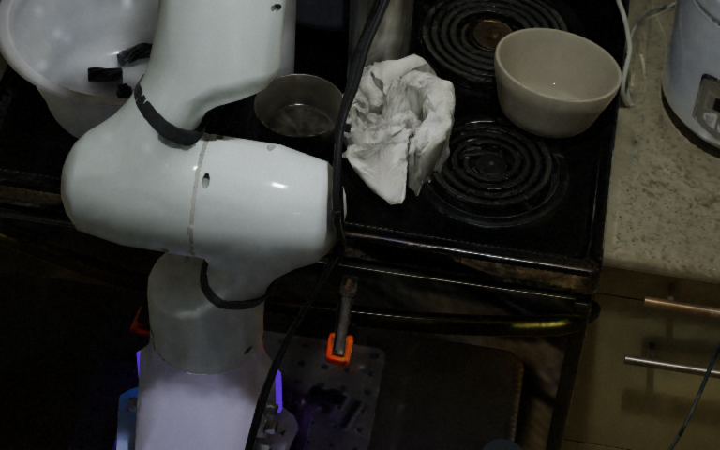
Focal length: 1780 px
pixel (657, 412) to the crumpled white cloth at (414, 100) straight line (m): 0.58
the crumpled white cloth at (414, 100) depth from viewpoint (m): 2.10
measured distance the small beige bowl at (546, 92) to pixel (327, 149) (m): 0.29
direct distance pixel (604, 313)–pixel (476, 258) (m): 0.28
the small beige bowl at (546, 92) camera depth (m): 2.22
